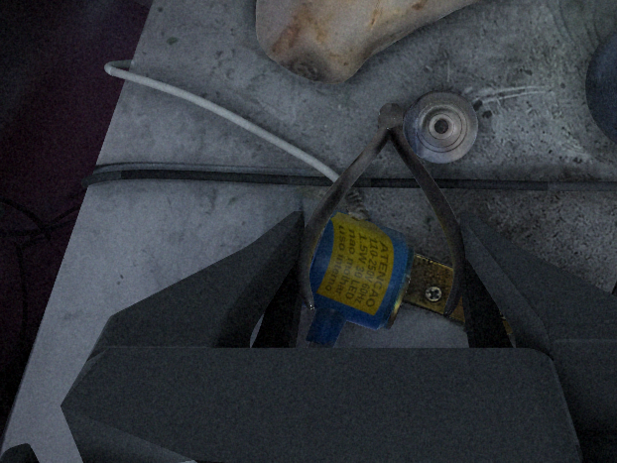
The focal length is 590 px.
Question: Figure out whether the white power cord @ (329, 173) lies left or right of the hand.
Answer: Left

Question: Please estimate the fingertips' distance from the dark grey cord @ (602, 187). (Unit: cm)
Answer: 11.1 cm

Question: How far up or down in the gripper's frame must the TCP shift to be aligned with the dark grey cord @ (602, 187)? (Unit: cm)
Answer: Down 2.6 cm

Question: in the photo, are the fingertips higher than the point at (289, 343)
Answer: Yes

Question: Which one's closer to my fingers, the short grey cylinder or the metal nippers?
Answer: The metal nippers

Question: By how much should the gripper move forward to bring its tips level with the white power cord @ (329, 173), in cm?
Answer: 7.0 cm

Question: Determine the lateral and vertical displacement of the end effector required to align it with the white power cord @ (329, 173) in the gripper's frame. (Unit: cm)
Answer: Left 2.1 cm, down 2.3 cm

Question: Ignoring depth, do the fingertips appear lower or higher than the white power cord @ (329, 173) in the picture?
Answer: Lower

